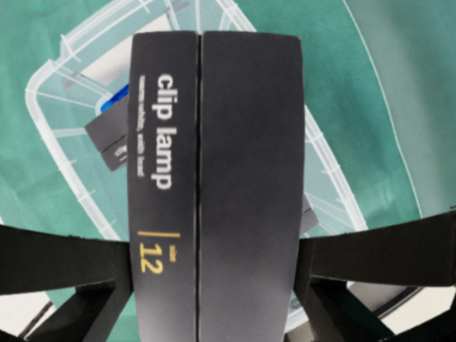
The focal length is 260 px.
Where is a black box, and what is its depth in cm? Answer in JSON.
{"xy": [237, 155], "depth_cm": 7.1}
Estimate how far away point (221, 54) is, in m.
0.07
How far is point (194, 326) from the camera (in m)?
0.07
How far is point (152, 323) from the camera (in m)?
0.07
